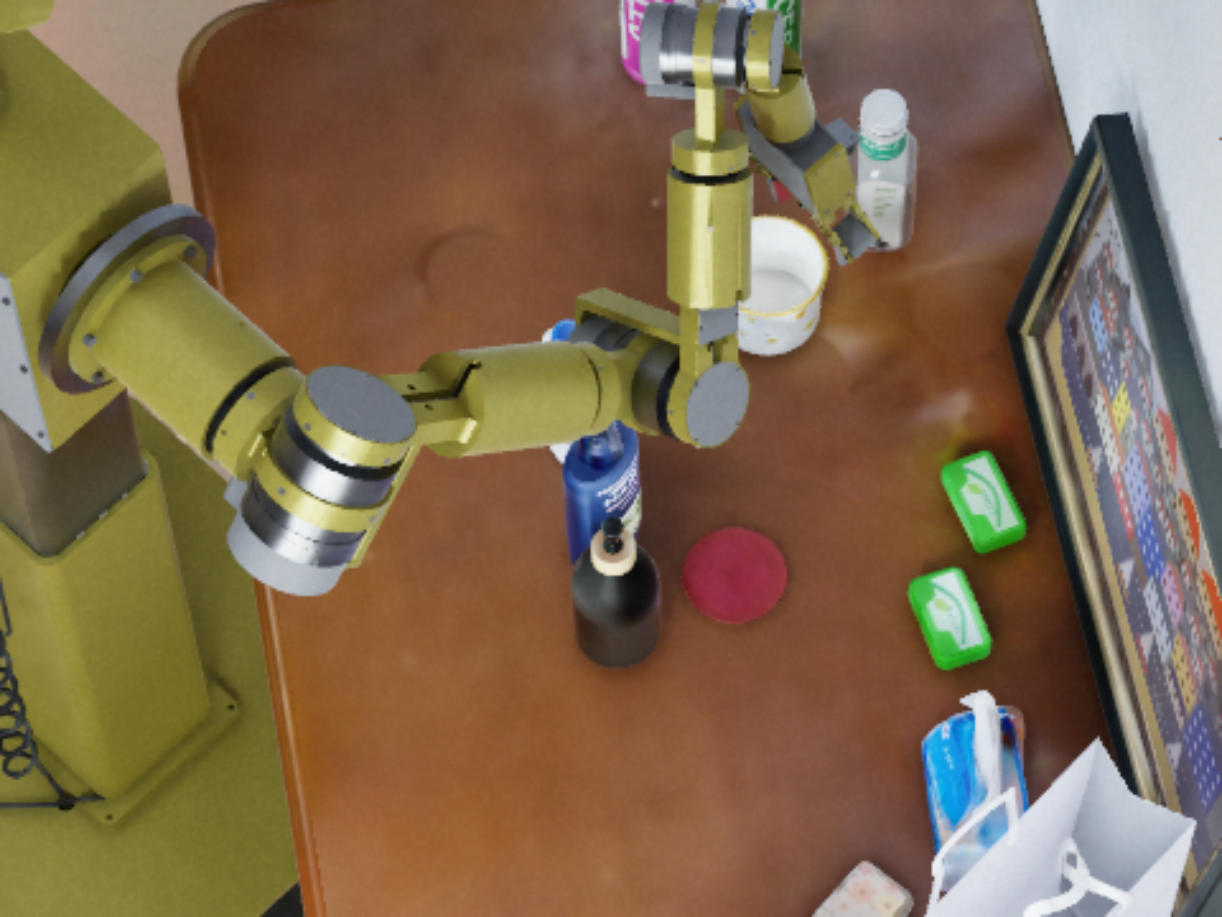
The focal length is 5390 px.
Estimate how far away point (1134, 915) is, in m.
4.262
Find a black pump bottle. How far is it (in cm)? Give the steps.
Pixel: (630, 617)
Edge pixels: (572, 610), (659, 605)
Apparent size = sqrt((659 - 572)^2 + (610 - 605)^2) = 87 px
Real size ≈ 7.4 cm
Depth = focal length * real size / apparent size = 5390 * 7.4 / 87 = 458.5 cm
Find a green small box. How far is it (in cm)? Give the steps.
Pixel: (983, 528)
Edge pixels: (961, 458), (1004, 544)
Apparent size = sqrt((1004 - 961)^2 + (544 - 458)^2) = 96 px
Real size ≈ 8.8 cm
Depth = focal length * real size / apparent size = 5390 * 8.8 / 96 = 494.1 cm
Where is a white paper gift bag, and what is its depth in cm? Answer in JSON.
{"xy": [1111, 834], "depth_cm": 432.4}
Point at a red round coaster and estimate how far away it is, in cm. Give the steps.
Pixel: (719, 559)
Edge pixels: (682, 575), (786, 575)
Apparent size = 786 - 682 = 104 px
Real size ≈ 9.1 cm
Depth = focal length * real size / apparent size = 5390 * 9.1 / 104 = 471.6 cm
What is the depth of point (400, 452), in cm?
408.1
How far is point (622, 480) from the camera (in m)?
4.590
